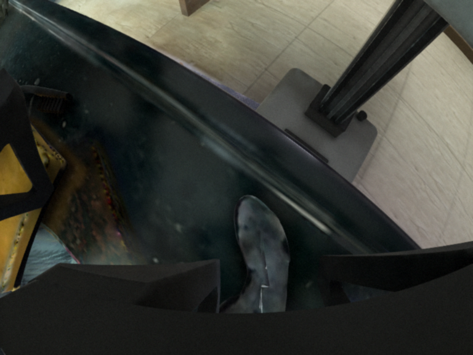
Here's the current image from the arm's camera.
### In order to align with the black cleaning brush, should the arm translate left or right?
Left.

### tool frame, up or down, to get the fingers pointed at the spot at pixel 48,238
Down.

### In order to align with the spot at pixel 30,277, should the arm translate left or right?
Left.

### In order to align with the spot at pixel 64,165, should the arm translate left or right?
Left.

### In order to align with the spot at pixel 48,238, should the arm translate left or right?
Left.

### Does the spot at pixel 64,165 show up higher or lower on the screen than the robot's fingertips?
Higher.

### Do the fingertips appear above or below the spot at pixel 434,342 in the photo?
Above.

